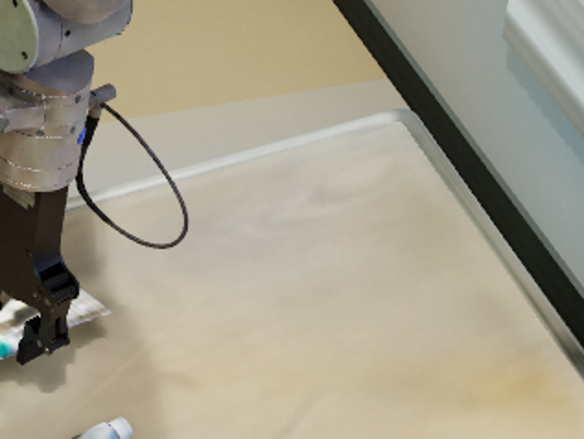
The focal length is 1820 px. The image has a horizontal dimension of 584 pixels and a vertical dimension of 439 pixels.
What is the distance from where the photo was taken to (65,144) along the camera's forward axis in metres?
1.135

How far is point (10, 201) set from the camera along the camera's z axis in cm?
117.9

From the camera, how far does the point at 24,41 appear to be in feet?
3.485

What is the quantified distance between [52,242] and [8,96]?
12.4 centimetres

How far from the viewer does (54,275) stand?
1.215 meters

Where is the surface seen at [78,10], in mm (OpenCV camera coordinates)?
(-121, -119, 1046)

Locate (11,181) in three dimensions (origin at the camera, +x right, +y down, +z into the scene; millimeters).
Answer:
(-174, -23, 1146)

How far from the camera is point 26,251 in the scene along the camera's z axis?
118.8cm

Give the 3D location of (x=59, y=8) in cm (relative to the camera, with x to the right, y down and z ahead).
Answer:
(-13.2, -12.0, 104.9)

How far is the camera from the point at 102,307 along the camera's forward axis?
1.285 metres

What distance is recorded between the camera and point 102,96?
1.179 m

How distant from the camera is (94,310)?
1.280 meters

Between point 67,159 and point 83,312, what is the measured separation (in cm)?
16.6

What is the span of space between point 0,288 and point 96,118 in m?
0.133

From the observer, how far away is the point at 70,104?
1116 millimetres

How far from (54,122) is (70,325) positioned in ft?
0.644
